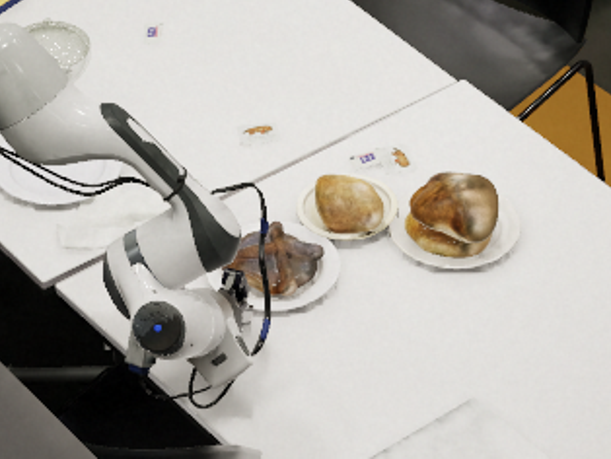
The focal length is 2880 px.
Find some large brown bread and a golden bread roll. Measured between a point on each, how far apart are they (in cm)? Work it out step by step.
Large brown bread: at (462, 218), depth ≈ 400.6 cm
Golden bread roll: at (353, 207), depth ≈ 405.5 cm
Offset in the image plane ≈ 15.3 cm
Depth offset = 405.5 - 400.6 = 4.9 cm
Total distance = sqrt(offset in the image plane^2 + depth offset^2) = sqrt(15.3^2 + 4.9^2) = 16.1 cm
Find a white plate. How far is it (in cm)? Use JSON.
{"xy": [508, 230], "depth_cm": 409.6}
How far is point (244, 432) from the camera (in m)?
3.778
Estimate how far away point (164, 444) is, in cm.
413.7
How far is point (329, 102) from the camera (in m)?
4.344
